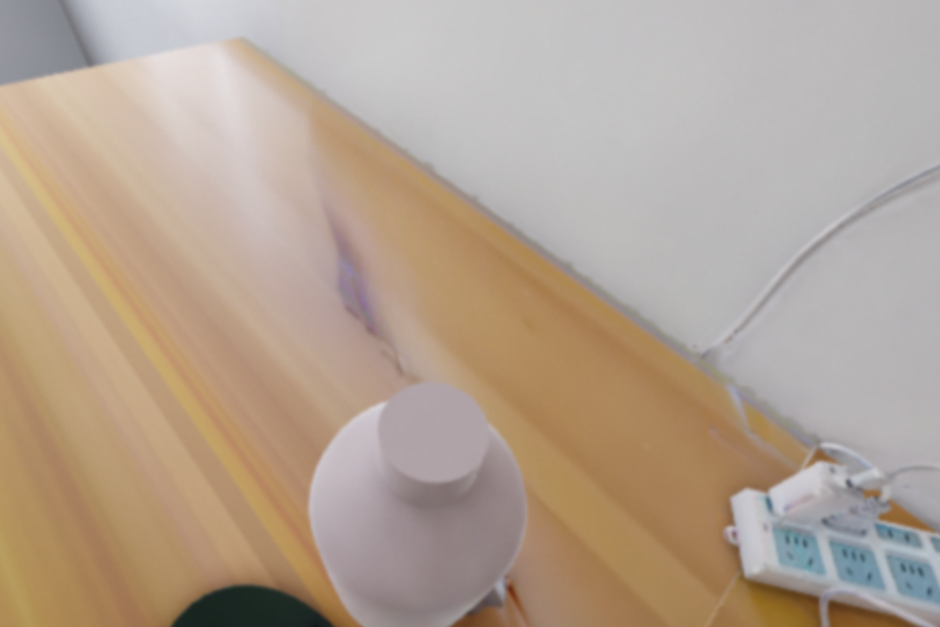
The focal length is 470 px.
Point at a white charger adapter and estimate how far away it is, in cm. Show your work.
Position in the image: (814, 491)
Edge pixels: (804, 470), (825, 517)
Span in the image = sqrt((825 - 804)^2 + (517 - 470)^2) = 51 px
Real span: about 3.7 cm
Distance = focal length * real span / span in the image = 470 * 3.7 / 51 = 34.1 cm
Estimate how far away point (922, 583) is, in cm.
34.3
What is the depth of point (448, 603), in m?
0.159
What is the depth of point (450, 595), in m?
0.157
